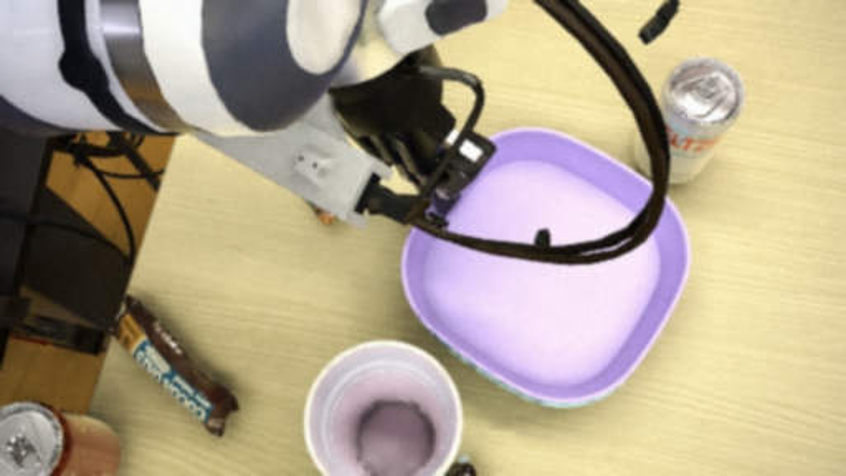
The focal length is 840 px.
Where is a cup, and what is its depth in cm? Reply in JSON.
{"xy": [407, 402], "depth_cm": 60.4}
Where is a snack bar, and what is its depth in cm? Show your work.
Location: (152, 336)
Edge pixels: (119, 314), (228, 419)
Span in the image = √((228 − 119)² + (419 − 314)²) = 151 px
True span ≈ 11.6 cm
Depth = focal length × true span / span in the image = 840 × 11.6 / 151 = 64.5 cm
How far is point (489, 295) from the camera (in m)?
0.607
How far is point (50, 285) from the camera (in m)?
0.814
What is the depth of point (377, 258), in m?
0.655
